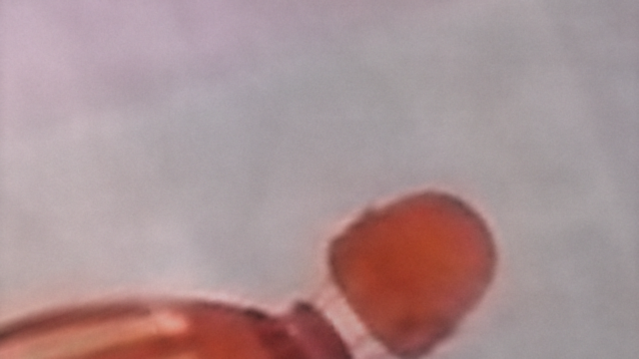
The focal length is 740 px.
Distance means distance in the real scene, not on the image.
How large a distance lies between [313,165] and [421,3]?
0.095 ft

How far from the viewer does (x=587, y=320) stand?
109 mm

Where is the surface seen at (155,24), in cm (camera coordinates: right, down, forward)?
(-2.4, -2.3, 10.9)

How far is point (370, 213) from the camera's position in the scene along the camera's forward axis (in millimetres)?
109

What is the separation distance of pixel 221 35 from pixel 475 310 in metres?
0.055

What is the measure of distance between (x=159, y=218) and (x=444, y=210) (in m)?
0.042

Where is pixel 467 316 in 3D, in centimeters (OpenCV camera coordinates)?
(2.2, 2.0, 10.8)

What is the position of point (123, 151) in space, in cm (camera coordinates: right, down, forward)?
(-2.9, -0.4, 10.8)

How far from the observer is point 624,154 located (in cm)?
10.9

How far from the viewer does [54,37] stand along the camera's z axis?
109mm

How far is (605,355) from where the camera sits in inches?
4.27

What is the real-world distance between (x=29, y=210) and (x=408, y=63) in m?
0.059

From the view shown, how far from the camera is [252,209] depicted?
0.354ft

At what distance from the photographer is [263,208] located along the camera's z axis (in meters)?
0.108

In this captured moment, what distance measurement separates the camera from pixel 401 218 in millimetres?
109

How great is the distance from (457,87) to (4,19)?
0.067m

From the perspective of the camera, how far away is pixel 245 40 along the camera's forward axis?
0.109 meters
